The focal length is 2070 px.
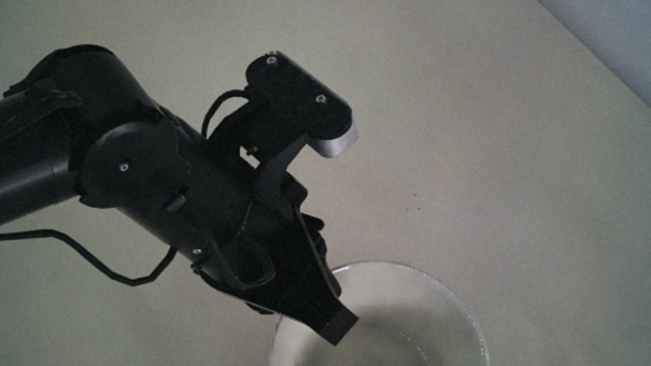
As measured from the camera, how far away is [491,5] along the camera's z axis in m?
1.504

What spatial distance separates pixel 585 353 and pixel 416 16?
27.6 cm

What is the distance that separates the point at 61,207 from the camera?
56.97 inches

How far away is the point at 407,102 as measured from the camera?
1.477m

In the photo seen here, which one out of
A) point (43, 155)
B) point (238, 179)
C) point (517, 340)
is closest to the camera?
point (43, 155)

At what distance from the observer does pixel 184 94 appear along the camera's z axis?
1.478m

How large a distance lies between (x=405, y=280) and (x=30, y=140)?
0.989 ft

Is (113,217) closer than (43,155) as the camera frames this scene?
No

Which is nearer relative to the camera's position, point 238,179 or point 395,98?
point 238,179

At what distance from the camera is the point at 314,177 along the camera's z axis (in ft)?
4.779

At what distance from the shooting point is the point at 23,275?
143.0 cm

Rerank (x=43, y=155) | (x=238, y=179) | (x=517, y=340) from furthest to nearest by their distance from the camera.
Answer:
(x=517, y=340)
(x=238, y=179)
(x=43, y=155)

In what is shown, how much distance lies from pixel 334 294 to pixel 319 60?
1.397ft

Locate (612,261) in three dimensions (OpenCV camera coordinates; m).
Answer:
(0.200, 0.054, 1.437)

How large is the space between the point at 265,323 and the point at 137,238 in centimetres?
10.9

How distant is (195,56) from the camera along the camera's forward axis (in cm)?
148.8

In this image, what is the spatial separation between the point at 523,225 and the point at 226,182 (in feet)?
1.388

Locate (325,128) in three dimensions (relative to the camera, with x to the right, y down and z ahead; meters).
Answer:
(0.000, -0.029, 1.086)

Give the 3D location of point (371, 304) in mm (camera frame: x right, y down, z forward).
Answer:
(27, 72, 1227)

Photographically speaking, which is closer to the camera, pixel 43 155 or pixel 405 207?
pixel 43 155

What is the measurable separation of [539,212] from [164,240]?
0.437 m

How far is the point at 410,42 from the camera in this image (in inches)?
58.80

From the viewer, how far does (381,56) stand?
4.887ft
